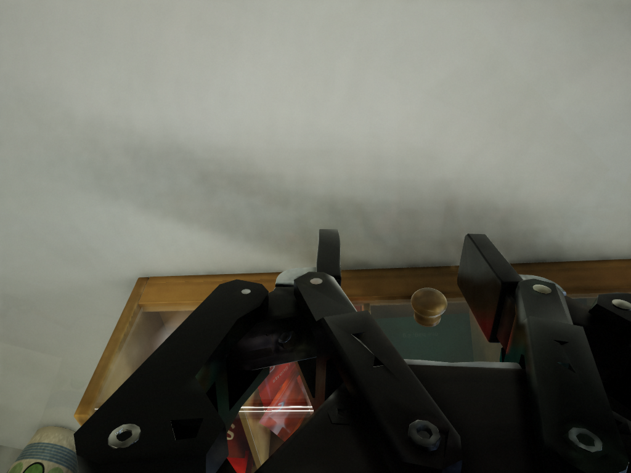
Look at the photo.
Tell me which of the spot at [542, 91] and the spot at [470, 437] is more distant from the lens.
The spot at [542, 91].
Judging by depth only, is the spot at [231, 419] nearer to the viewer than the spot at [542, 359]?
No.
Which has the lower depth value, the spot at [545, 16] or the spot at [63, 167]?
The spot at [545, 16].
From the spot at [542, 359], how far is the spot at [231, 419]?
2.8 inches.
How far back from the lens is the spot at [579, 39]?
7.7 inches.
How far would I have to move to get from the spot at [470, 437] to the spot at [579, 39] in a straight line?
7.4 inches.
